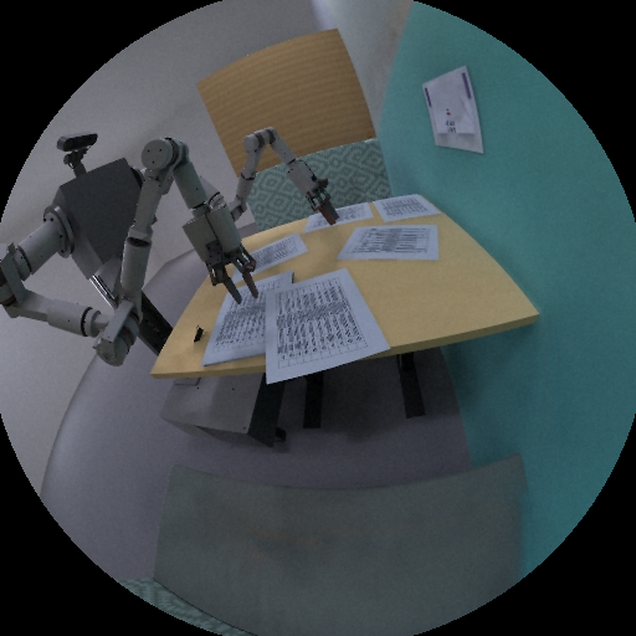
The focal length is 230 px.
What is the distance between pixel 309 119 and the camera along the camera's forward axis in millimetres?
1195

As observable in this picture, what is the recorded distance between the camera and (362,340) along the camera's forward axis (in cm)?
39.2

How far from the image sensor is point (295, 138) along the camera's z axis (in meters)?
1.301

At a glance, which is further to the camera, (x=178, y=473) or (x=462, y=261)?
(x=178, y=473)

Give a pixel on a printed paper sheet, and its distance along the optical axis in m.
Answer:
[229,337], 0.504 m

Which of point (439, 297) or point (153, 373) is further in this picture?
point (153, 373)

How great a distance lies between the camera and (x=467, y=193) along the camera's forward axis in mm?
465

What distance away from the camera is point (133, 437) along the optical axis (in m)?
1.257

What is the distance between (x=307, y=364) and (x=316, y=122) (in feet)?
5.528

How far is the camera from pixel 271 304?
0.530 meters

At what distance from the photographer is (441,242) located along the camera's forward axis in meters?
0.542

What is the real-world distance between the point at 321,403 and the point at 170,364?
783 millimetres

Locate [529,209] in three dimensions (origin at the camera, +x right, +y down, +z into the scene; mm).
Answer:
(381, -196, 251)

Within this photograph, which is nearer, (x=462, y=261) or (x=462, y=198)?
(x=462, y=261)

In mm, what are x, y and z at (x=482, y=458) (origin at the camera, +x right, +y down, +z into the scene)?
(596, 511, 564)

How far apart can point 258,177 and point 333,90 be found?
0.884 m

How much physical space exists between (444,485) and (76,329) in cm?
87.4

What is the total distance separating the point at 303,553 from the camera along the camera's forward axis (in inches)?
13.33

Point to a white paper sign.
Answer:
[460,131]
